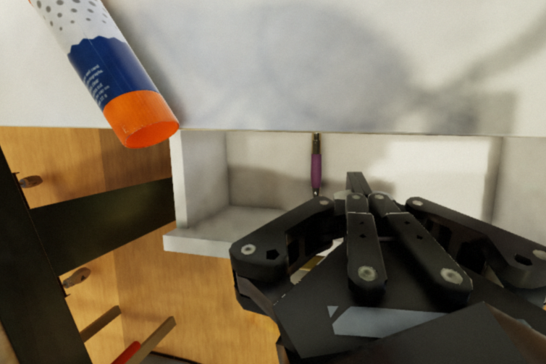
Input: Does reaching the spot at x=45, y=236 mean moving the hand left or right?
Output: Left for the spot at x=45, y=236.
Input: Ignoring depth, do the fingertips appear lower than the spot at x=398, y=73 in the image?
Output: Yes.
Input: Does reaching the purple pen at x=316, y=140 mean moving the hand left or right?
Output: Left for the purple pen at x=316, y=140.
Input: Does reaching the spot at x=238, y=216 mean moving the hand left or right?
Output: Left for the spot at x=238, y=216.
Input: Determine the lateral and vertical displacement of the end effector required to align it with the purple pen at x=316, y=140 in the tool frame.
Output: Shift 2.7 centimetres left and 1.3 centimetres up.
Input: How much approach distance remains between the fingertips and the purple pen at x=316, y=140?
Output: About 8.2 centimetres, forward only.
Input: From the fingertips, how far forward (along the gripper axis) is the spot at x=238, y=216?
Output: Around 5.6 centimetres forward.
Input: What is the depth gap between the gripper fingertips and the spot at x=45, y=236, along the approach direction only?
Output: About 9.4 centimetres along the axis.
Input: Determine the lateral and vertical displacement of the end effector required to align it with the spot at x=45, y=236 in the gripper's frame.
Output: Move the gripper 40.8 centimetres left and 13.4 centimetres down.
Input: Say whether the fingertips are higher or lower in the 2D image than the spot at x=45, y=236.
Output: In the 2D image, the fingertips appear higher than the spot at x=45, y=236.
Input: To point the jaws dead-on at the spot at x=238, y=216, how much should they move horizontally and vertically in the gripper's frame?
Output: In the end effector's frame, pointing the fingers straight at the spot at x=238, y=216 calls for a shift of 11.3 centimetres left and 6.9 centimetres down.
